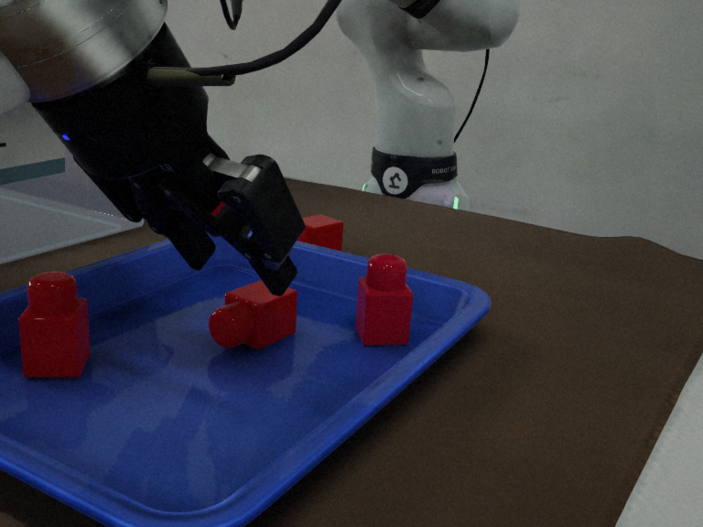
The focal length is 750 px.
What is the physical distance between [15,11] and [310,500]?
246 mm

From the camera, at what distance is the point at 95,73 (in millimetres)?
323

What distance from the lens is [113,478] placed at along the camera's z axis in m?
0.357

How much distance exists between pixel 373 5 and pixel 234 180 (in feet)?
2.222

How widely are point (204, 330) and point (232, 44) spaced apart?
1403 mm

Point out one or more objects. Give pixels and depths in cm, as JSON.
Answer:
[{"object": "red block", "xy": [234, 328], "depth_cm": 47.4}]

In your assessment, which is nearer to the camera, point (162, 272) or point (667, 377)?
point (667, 377)

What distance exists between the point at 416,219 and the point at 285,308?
0.362 meters

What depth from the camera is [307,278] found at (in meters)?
0.606

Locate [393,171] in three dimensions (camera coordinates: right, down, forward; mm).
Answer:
(56, -124, 1021)

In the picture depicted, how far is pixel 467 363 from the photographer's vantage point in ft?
1.646

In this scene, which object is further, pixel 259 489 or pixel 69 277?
pixel 69 277

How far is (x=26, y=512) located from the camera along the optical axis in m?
0.335

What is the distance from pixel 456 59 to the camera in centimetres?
148.8

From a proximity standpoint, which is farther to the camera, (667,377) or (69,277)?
(667,377)

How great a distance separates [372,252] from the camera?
715mm

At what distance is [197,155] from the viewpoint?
1.246 ft

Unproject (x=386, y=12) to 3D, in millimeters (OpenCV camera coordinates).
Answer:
(45, -324, 974)
